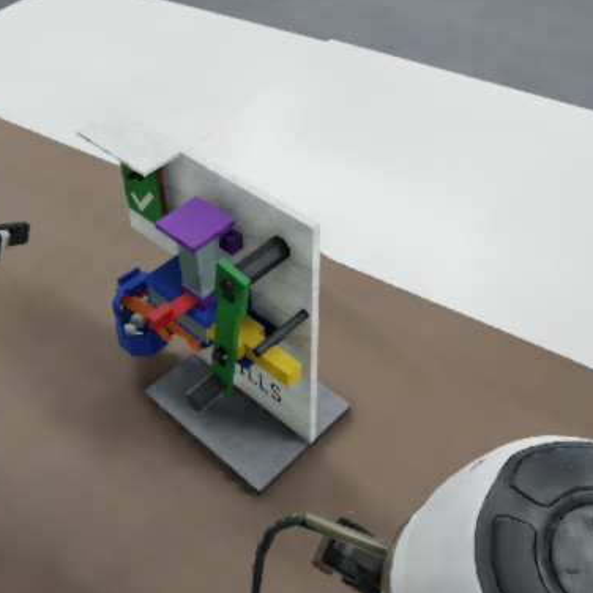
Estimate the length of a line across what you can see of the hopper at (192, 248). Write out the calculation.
Physical span ~ 12.0 cm
Edge pixels: (187, 312), (197, 196)
Span in the image = sqrt((197 - 187)**2 + (312 - 196)**2) = 116 px
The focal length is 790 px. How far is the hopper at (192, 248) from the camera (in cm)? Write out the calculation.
Distance from the camera = focal length * physical span / span in the image = 790 * 12.0 / 116 = 81.7 cm
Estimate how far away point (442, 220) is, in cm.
122.8
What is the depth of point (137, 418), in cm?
97.1
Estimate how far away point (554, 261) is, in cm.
114.5
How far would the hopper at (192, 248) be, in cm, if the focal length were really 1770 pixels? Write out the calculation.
Distance from the camera = focal length * physical span / span in the image = 1770 * 12.0 / 116 = 183.1 cm
